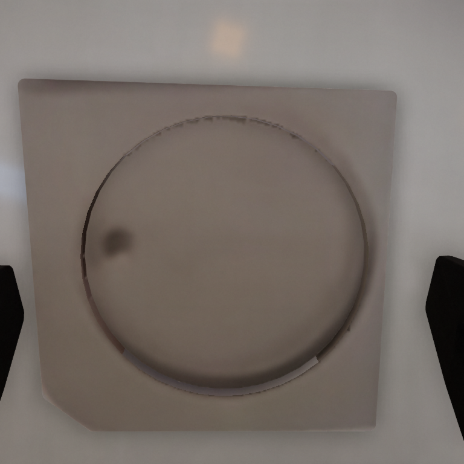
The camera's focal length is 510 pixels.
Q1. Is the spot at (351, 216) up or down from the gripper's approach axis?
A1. Up

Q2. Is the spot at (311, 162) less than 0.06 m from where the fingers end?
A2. Yes

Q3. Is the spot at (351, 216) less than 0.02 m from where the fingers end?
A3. No

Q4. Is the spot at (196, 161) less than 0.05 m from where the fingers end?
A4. Yes

